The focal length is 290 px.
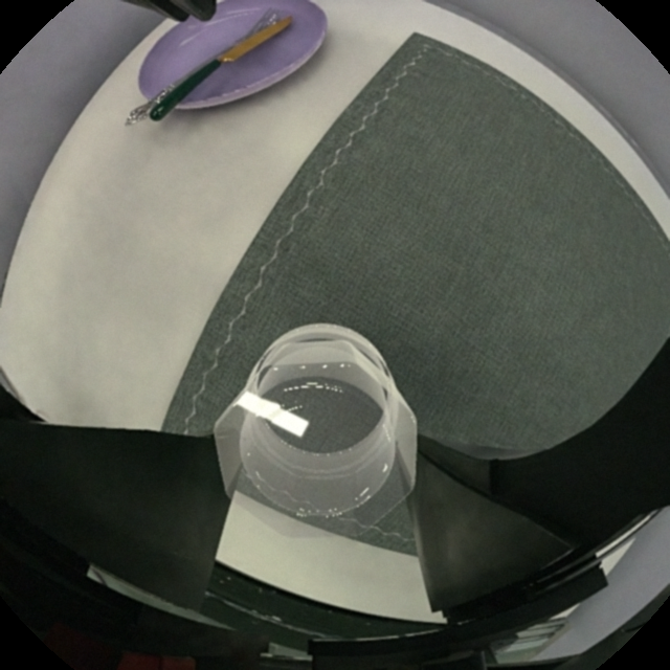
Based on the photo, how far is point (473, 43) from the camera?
0.615ft

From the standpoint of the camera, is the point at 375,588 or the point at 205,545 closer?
the point at 205,545

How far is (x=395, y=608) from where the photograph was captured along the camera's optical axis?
231mm

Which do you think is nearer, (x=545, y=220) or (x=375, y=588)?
(x=545, y=220)

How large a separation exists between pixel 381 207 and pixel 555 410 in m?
0.24

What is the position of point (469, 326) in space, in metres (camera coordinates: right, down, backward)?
(0.103, -0.007, -0.208)

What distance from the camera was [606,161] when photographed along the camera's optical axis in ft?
0.63

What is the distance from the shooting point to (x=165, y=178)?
0.663 feet

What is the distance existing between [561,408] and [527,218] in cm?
17.8

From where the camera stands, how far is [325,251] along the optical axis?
0.667ft

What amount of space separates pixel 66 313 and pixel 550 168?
0.51 m

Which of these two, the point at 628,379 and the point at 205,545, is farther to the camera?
the point at 628,379

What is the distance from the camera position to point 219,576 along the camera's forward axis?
0.23 m

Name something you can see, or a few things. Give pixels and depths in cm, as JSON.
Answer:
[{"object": "knife", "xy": [213, 66], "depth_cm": 16.3}, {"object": "clear glass", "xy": [288, 430], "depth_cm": 8.3}]

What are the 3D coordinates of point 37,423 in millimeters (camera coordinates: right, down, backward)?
(-44, 13, -26)

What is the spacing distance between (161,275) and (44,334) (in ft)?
0.62

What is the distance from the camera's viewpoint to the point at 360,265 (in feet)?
0.67

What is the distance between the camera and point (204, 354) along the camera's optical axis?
20.8 cm
